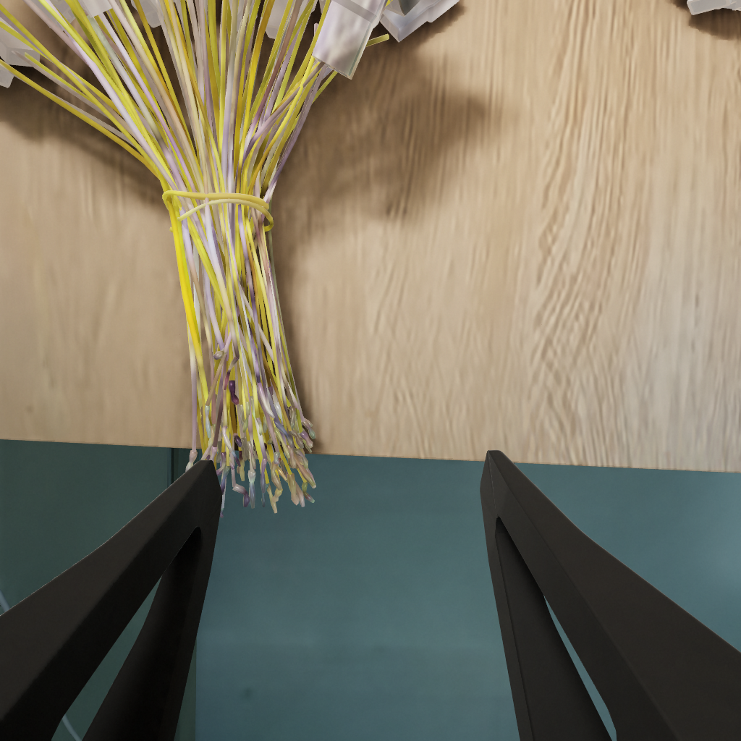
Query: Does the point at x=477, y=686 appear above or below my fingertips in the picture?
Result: below
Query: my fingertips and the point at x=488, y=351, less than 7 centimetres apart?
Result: no
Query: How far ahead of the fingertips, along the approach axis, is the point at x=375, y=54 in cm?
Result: 14 centimetres
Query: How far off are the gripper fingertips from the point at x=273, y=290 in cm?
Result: 7 centimetres
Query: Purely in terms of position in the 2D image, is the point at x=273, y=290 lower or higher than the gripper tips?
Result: higher
